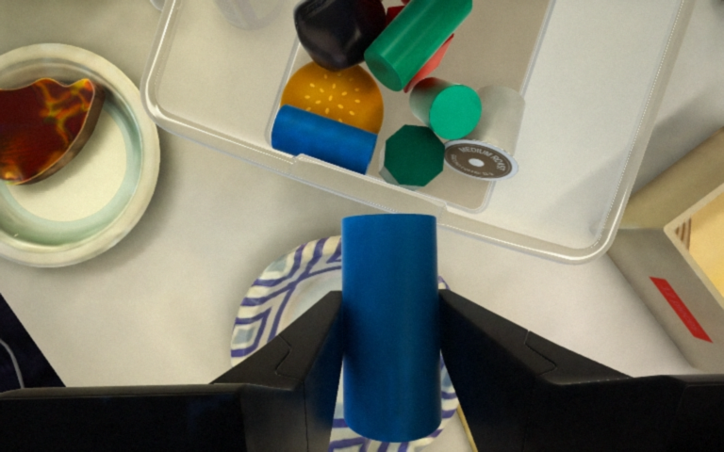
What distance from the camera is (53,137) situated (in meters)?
0.23

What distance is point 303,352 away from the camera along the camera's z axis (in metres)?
0.06

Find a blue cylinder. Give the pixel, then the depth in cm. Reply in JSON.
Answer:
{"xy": [397, 284], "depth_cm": 8.9}

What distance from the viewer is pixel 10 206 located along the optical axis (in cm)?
24.0

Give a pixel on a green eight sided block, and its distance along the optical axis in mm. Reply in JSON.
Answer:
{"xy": [415, 161], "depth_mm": 210}

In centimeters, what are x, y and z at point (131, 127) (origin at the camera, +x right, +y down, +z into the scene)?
(-16.4, -7.0, 23.8)

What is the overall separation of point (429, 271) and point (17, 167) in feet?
0.96

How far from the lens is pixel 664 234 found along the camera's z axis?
188 mm

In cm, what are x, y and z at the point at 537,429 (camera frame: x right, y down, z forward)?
(2.9, 3.4, 5.6)

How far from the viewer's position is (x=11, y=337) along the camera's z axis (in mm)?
987

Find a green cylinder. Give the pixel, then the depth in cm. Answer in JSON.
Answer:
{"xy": [414, 32], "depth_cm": 17.7}

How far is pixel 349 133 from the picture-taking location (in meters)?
0.20

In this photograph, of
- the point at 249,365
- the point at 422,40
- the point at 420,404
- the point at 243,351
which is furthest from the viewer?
the point at 243,351

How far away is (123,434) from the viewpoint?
0.109 feet

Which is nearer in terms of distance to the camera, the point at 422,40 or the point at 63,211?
the point at 422,40

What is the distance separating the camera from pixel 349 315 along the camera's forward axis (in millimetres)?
95

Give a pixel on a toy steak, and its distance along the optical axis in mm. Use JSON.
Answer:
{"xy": [31, 122], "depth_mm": 226}

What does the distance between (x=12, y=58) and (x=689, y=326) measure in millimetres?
487

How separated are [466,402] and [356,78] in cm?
20.2

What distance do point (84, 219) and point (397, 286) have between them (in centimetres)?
26.0

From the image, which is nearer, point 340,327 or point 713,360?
point 340,327
